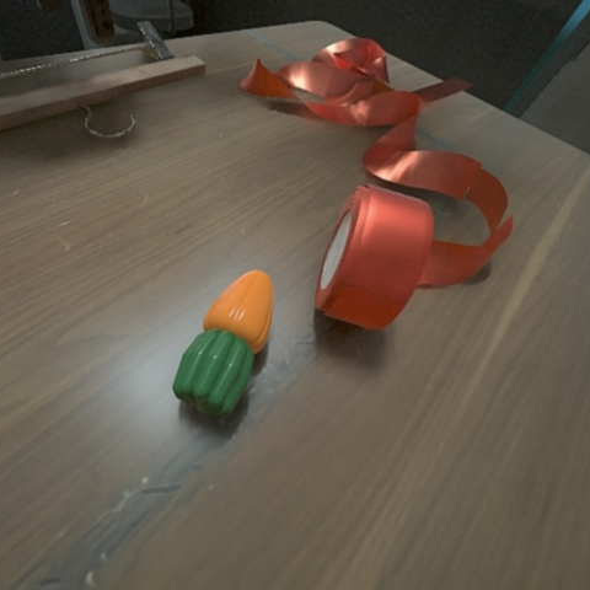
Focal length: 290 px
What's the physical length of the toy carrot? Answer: The longest visible dimension of the toy carrot is 9 cm.
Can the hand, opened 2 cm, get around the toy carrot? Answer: no
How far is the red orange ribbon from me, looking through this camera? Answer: The z-distance from the camera to the red orange ribbon is 15 cm.
